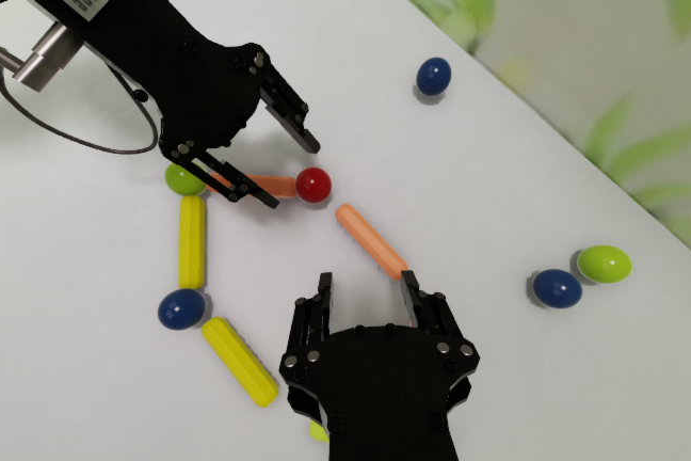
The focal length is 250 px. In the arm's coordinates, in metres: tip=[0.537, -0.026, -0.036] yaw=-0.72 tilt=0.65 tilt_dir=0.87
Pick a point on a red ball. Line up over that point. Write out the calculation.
Red ball: at (306, 181)
Where the gripper would land: (363, 278)
Error right in the picture: about -0.048 m
Error up in the picture: about 0.082 m
Picture right, in the arm's axes = (cos(yaw), sin(yaw)) = (cos(-0.72), sin(-0.72)) = (0.752, -0.659)
Picture up, in the arm's axes = (-sin(yaw), cos(yaw)) = (0.659, 0.752)
Move = error right * picture right + error up * picture up = -0.048 * (0.752, -0.659) + 0.082 * (0.659, 0.752) = (0.018, 0.093) m
Goal = tip + move = (0.537, -0.026) + (0.018, 0.093) = (0.555, 0.067) m
Length of the move = sqrt(0.018^2 + 0.093^2) = 0.095 m
Lined up before moving (within 0.02 m)? 0.095 >= 0.02, so no
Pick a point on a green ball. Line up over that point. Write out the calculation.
Green ball: at (593, 260)
Where the gripper would land: (363, 278)
Error right in the picture: about 0.195 m
Error up in the picture: about 0.009 m
Picture right, in the arm's axes = (cos(yaw), sin(yaw)) = (cos(-0.72), sin(-0.72)) = (0.752, -0.659)
Picture up, in the arm's axes = (-sin(yaw), cos(yaw)) = (0.659, 0.752)
Move = error right * picture right + error up * picture up = 0.195 * (0.752, -0.659) + 0.009 * (0.659, 0.752) = (0.153, -0.122) m
Goal = tip + move = (0.537, -0.026) + (0.153, -0.122) = (0.690, -0.148) m
Length of the move = sqrt(0.153^2 + (-0.122)^2) = 0.196 m
Lined up before moving (within 0.02 m)? 0.196 >= 0.02, so no
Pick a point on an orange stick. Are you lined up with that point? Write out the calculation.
Orange stick: at (353, 219)
Where the gripper would land: (363, 278)
Error right in the picture: about -0.008 m
Error up in the picture: about 0.052 m
Picture right, in the arm's axes = (cos(yaw), sin(yaw)) = (cos(-0.72), sin(-0.72)) = (0.752, -0.659)
Picture up, in the arm's axes = (-sin(yaw), cos(yaw)) = (0.659, 0.752)
Move = error right * picture right + error up * picture up = -0.008 * (0.752, -0.659) + 0.052 * (0.659, 0.752) = (0.028, 0.044) m
Goal = tip + move = (0.537, -0.026) + (0.028, 0.044) = (0.565, 0.018) m
Length of the move = sqrt(0.028^2 + 0.044^2) = 0.052 m
Lined up (within 0.02 m)? 0.052 >= 0.02, so no
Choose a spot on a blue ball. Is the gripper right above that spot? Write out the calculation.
Blue ball: at (548, 291)
Where the gripper would land: (363, 278)
Error right in the picture: about 0.151 m
Error up in the picture: about -0.015 m
Picture right, in the arm's axes = (cos(yaw), sin(yaw)) = (cos(-0.72), sin(-0.72)) = (0.752, -0.659)
Picture up, in the arm's axes = (-sin(yaw), cos(yaw)) = (0.659, 0.752)
Move = error right * picture right + error up * picture up = 0.151 * (0.752, -0.659) + (-0.015) * (0.659, 0.752) = (0.104, -0.111) m
Goal = tip + move = (0.537, -0.026) + (0.104, -0.111) = (0.641, -0.137) m
Length of the move = sqrt(0.104^2 + (-0.111)^2) = 0.152 m
Lined up (within 0.02 m)? 0.152 >= 0.02, so no
